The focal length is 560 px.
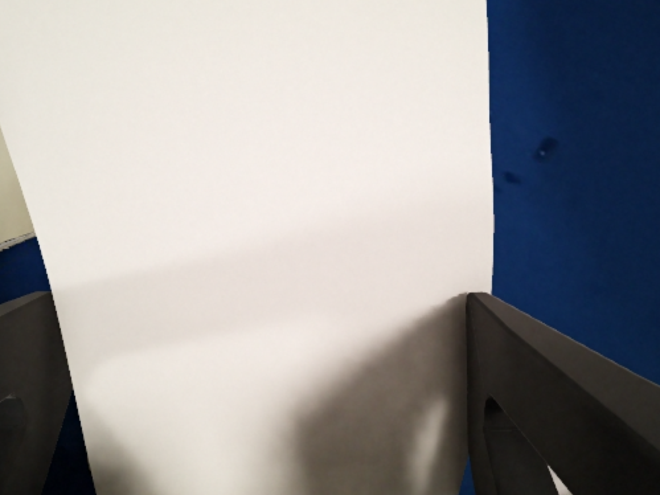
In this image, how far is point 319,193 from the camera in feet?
0.259

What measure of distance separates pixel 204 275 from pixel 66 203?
21mm

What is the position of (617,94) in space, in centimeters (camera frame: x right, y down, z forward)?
(10.2, -5.4, 20.0)

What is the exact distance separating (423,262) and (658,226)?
15.6cm

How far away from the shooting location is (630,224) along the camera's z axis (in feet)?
0.654

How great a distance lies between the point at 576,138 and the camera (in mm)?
203

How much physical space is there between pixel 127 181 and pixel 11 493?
41 millimetres

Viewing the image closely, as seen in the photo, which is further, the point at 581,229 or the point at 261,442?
the point at 581,229

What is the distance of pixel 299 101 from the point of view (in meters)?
0.080

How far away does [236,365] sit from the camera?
0.077 metres

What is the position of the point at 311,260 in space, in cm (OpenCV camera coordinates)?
(-0.3, 0.2, 7.8)

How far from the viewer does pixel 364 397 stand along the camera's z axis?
0.254 ft

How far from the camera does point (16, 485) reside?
6.8 cm

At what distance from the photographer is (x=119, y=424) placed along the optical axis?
75mm

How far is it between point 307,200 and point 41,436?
47 mm

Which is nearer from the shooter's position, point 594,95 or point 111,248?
point 111,248

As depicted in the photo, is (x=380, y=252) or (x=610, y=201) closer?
(x=380, y=252)

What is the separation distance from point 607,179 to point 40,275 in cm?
23.8

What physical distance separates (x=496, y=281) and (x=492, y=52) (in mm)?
85

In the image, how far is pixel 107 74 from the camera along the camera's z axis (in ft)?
0.257

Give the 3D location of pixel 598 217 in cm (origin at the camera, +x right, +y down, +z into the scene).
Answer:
(9.6, -1.1, 20.2)
